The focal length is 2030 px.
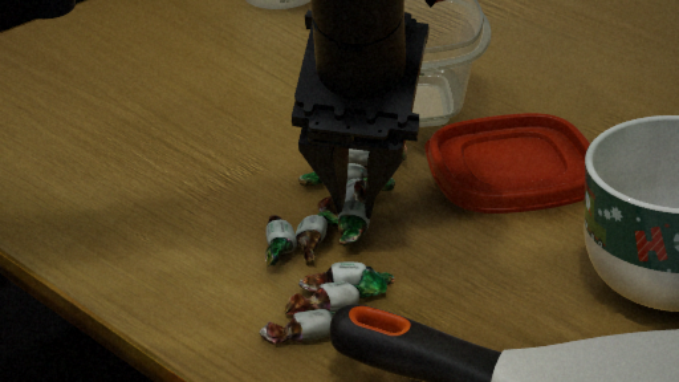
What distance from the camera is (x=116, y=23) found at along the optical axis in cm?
163.8

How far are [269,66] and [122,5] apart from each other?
169mm

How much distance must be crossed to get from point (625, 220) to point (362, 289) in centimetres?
17.5

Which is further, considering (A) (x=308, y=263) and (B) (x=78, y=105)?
(B) (x=78, y=105)

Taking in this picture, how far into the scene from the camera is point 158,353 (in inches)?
48.92

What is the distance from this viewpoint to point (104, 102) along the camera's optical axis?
152.2 cm

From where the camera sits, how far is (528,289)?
1.292 meters

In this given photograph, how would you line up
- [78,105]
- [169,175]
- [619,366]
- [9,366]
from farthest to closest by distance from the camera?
[9,366] > [78,105] > [169,175] > [619,366]

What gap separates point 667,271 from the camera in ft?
4.010

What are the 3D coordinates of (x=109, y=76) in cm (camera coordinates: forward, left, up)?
(155.9, 17.7, 8.8)

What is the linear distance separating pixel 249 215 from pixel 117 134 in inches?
6.08

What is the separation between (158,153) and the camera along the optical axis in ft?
4.772

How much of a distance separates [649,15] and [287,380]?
0.558 metres

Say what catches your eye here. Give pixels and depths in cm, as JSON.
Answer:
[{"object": "red plastic lid", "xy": [496, 157], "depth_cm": 142.5}, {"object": "wrapped candy", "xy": [349, 228], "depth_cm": 133.2}]

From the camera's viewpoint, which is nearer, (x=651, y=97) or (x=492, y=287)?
(x=492, y=287)

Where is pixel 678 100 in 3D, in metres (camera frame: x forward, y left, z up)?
(1.503, -0.251, 0.067)

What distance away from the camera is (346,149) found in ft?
4.382

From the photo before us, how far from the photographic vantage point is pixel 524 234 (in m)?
1.349
